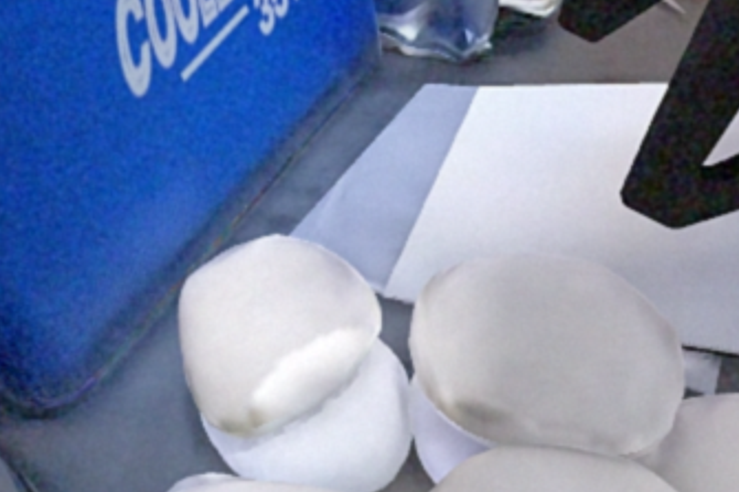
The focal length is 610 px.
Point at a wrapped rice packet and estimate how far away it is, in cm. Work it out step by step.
Position in the image: (259, 329)
Edge pixels: (187, 384), (356, 271)
Span in pixels = √((356 − 187)² + (384 − 271)²) = 203 px
Actual span ≈ 8.9 cm
Distance = focal length × actual span ÷ span in pixels = 610 × 8.9 ÷ 203 = 26.7 cm
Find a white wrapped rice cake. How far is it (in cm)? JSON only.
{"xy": [612, 349], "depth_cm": 20.9}
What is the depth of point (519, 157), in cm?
43.3
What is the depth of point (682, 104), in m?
0.109
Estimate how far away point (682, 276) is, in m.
0.316
